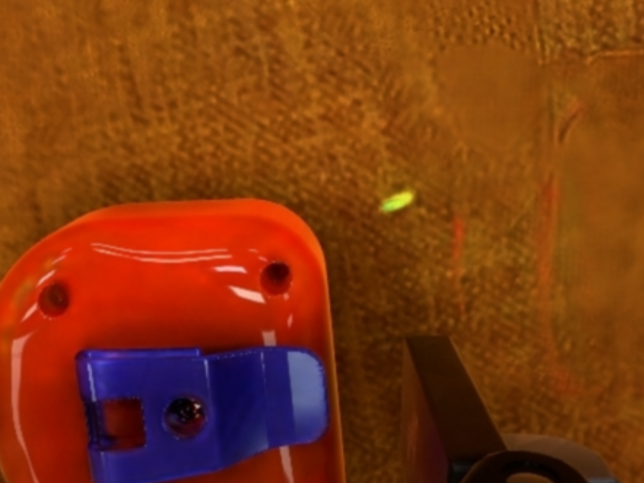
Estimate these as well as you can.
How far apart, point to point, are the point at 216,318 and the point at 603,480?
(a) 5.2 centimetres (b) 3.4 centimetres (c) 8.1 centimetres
a
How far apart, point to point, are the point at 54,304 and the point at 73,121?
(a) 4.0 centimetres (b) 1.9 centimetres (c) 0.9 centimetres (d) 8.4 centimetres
a
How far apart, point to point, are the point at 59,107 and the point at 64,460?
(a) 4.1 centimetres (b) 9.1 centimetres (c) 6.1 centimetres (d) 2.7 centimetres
c
